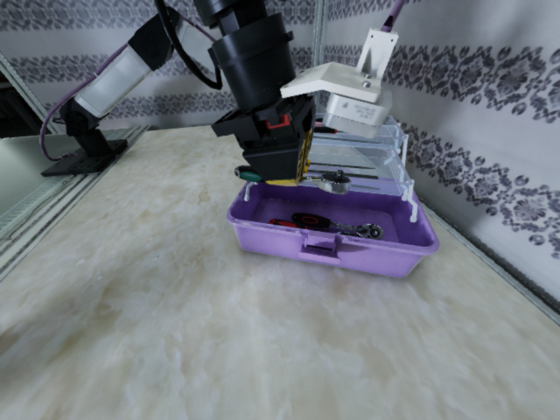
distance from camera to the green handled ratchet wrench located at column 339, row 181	20 centimeters.
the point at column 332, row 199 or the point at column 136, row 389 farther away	The point at column 332, row 199.
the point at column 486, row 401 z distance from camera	17 centimeters.
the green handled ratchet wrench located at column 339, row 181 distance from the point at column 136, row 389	29 centimeters.
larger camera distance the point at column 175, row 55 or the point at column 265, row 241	The point at column 175, row 55.
